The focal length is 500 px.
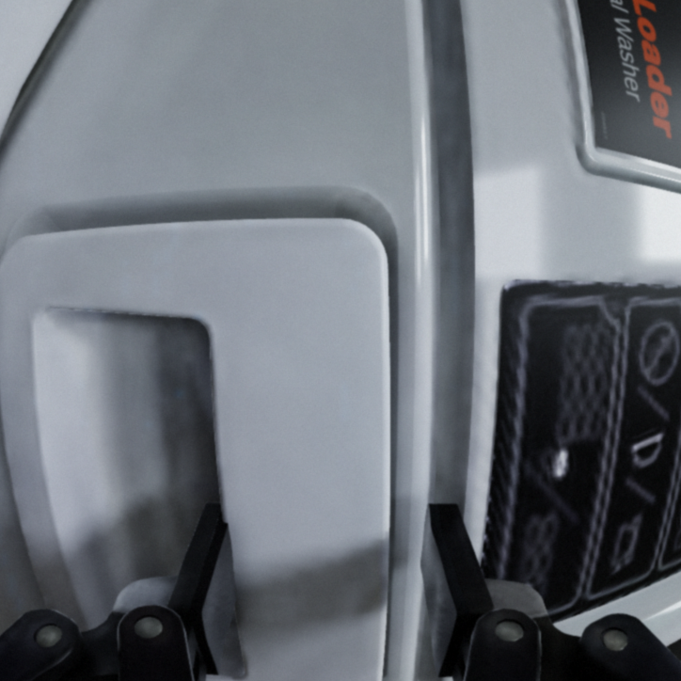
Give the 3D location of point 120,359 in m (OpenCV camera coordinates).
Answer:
(-0.057, 0.005, 0.120)

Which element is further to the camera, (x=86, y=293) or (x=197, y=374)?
(x=197, y=374)

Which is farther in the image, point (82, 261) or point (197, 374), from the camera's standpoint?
point (197, 374)

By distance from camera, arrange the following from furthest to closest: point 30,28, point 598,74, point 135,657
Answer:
1. point 598,74
2. point 30,28
3. point 135,657

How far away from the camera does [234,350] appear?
3.93 inches

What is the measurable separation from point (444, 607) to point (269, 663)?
0.186 ft

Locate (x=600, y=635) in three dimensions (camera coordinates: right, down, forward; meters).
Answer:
(0.044, 0.050, 0.066)

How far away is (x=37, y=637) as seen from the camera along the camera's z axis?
6.3cm

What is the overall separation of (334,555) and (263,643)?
0.034 metres

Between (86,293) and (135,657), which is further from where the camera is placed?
(86,293)

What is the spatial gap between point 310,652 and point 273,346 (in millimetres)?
80

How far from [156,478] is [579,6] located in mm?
182

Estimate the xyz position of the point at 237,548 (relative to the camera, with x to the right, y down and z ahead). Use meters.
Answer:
(-0.023, 0.047, 0.104)

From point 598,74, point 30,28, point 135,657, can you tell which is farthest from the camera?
point 598,74

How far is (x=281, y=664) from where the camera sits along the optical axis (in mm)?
111

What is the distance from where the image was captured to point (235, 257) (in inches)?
3.90

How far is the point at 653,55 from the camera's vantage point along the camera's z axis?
11.8cm

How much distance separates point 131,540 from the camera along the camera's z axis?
0.403 feet

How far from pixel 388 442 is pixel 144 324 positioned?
0.069 m

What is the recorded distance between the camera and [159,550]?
128mm

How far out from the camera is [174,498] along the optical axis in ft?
0.421

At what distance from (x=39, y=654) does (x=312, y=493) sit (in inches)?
2.54

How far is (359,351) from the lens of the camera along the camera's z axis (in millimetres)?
101
